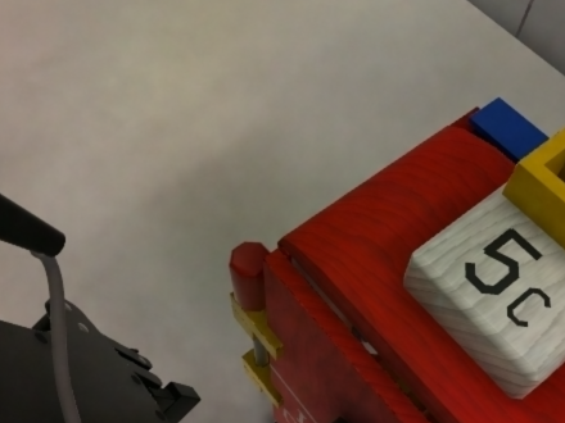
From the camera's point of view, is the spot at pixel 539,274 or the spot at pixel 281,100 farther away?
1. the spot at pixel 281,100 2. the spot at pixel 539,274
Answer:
1.
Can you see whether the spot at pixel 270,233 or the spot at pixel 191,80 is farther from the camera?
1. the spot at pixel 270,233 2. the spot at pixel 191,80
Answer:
2.
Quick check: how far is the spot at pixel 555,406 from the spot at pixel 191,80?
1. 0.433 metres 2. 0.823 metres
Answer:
1.
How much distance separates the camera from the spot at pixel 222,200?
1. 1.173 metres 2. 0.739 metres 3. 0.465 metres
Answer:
3.
